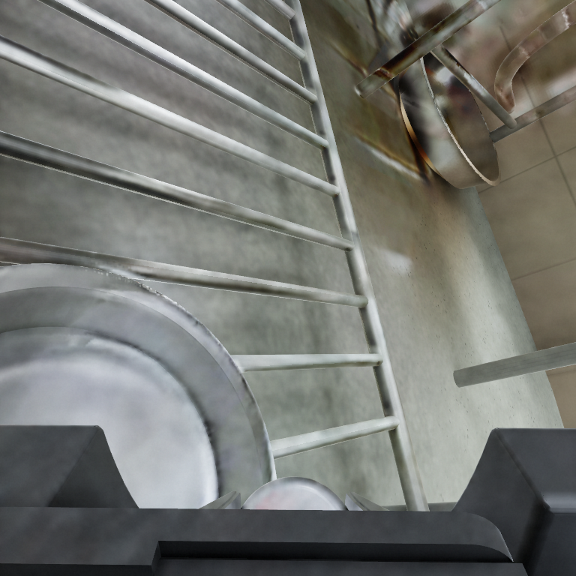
1. Camera distance of the spot at (269, 290)? (Unit: cm)
around 45.6 centimetres
2. Camera distance of the steel drying rack at (214, 206)? (Unit: cm)
around 43.6 centimetres
3. Camera distance of the spot at (465, 106)? (Unit: cm)
around 141.0 centimetres
4. Camera distance of the spot at (115, 98)? (Unit: cm)
around 39.2 centimetres
5. Camera distance of the spot at (549, 566)? (Unit: cm)
around 4.4 centimetres
6. Camera distance of the spot at (310, 298)? (Unit: cm)
around 50.4 centimetres
